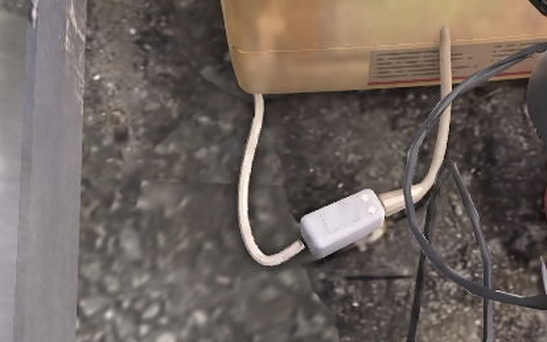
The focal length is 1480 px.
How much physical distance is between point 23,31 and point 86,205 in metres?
0.237

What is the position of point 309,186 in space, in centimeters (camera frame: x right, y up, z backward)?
(3.5, -1.5, -141.3)

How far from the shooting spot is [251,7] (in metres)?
1.231

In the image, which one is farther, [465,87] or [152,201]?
[152,201]

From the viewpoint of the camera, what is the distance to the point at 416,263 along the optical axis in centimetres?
138.7

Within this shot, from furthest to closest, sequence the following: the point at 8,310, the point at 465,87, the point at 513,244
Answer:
the point at 513,244 → the point at 8,310 → the point at 465,87

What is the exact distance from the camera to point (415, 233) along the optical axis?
2.755 feet

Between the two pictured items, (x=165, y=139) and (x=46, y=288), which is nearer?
(x=46, y=288)

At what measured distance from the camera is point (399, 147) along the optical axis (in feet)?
4.669

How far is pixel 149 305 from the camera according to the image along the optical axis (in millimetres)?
1382

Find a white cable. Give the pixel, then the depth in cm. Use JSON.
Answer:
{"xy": [349, 234], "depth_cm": 135.5}

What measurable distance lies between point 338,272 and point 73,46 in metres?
0.330

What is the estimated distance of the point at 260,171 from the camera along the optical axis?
4.657ft

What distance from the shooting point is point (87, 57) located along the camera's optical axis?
1.462 metres

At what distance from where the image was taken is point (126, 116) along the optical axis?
4.727 feet

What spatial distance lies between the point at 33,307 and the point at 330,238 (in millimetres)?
293

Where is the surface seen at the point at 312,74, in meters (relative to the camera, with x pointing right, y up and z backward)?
(0.036, 0.090, -1.379)

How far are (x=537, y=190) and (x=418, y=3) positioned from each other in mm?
264
